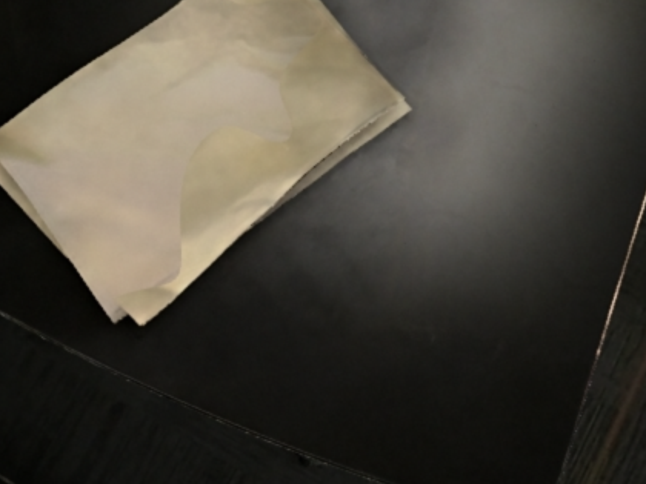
Q: Tell me the distance from the viewpoint to the beige napkin located at (x=216, y=212). In centimetres, please. Number only.
A: 40.7
Q: What is the true 3D distance from the beige napkin located at (x=216, y=212) to point (x=556, y=481), in centimetres? Number only.
A: 18.6
Q: For the log: distance between point (x=629, y=82) and point (x=454, y=258), in centimetres? Number only.
A: 12.0
